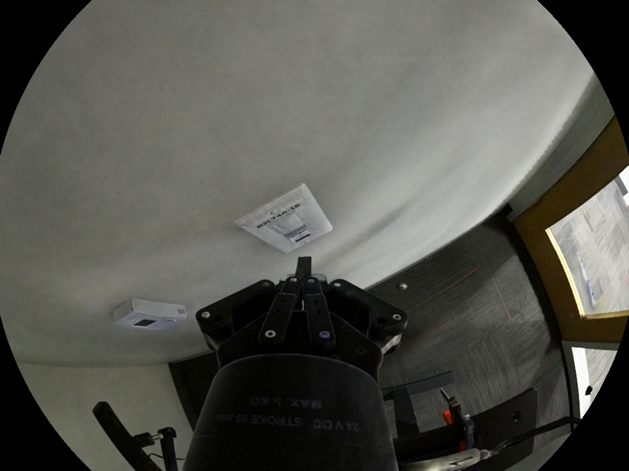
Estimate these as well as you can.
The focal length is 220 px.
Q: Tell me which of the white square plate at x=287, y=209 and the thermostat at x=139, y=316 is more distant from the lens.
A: thermostat
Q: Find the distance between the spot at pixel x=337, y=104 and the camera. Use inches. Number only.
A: 5.2
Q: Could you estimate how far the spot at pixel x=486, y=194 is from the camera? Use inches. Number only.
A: 21.2
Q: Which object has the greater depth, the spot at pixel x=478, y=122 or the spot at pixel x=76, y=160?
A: spot at pixel x=478, y=122
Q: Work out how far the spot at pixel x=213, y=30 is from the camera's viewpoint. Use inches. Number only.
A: 2.5
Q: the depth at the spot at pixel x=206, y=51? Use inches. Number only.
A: 2.8
